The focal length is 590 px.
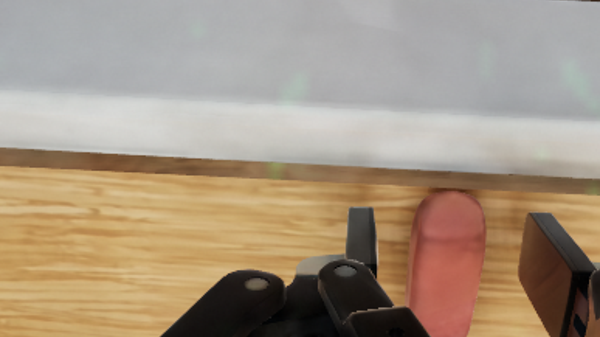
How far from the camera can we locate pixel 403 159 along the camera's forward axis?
0.582ft

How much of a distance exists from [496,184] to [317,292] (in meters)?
0.078

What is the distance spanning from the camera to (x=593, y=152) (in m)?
0.169

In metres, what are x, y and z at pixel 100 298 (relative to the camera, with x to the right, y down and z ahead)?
(-0.071, 0.046, 0.211)

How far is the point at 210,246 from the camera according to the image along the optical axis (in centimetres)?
19.4

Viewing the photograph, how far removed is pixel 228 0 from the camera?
266mm

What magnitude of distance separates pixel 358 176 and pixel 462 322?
0.059m

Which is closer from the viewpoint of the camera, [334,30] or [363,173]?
[363,173]

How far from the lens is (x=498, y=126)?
16.9 cm

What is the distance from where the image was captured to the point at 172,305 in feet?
0.688

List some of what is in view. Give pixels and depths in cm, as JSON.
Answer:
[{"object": "pink eraser", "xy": [461, 244], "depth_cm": 16.9}]

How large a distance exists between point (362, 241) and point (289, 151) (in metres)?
0.047

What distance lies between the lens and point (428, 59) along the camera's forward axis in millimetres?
210

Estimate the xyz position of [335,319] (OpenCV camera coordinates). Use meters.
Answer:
(0.007, 0.028, 0.109)

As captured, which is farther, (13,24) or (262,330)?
(13,24)

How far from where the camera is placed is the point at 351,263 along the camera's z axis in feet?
0.412

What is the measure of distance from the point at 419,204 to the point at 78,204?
10.7 centimetres
